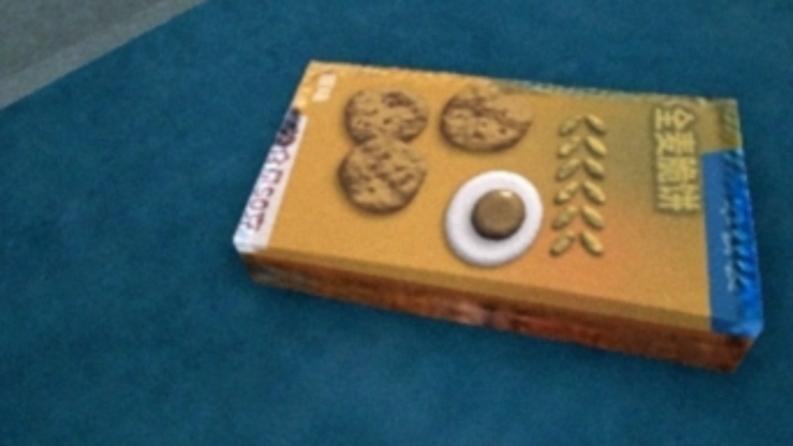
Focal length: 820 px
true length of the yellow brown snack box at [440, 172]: 14.9 centimeters
